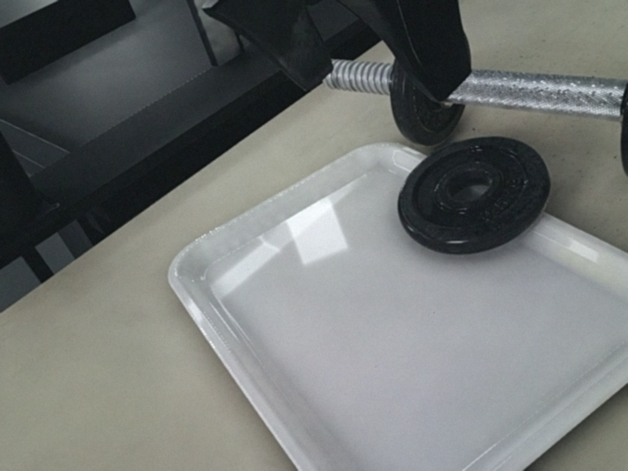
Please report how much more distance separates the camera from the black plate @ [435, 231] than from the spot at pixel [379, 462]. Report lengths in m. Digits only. 0.088
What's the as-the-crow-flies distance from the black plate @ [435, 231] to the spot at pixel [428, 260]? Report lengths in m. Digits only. 0.019
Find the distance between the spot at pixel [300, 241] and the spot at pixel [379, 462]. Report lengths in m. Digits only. 0.176
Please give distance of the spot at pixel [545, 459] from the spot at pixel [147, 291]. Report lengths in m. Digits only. 0.277
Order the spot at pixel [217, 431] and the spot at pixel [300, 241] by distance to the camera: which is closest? spot at pixel [217, 431]
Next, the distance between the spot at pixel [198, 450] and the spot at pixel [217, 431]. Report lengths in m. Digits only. 0.013
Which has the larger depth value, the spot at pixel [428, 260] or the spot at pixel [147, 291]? spot at pixel [147, 291]
